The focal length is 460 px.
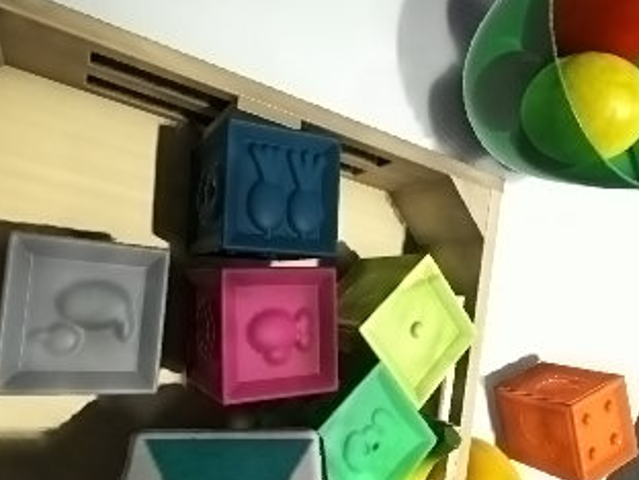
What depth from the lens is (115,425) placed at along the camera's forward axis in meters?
0.193

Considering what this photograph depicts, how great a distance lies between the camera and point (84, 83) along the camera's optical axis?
194 mm

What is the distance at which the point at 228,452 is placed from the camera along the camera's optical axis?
0.160 metres

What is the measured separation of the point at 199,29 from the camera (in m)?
0.241

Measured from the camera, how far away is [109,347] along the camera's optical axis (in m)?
0.151

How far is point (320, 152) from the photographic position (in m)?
0.208

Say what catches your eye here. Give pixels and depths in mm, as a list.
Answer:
- magenta block (265, 353): 184 mm
- lime block (408, 318): 228 mm
- grey box (54, 345): 141 mm
- blue block (257, 173): 190 mm

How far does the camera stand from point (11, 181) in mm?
181

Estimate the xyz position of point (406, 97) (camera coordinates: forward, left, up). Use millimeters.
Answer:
(313, -45, 86)

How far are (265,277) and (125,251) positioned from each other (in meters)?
0.056

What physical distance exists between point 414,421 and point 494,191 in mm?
128

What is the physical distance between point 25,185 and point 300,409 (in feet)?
0.530

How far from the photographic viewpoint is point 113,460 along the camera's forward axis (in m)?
0.191

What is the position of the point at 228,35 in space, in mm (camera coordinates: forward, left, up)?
(249, 55, 105)
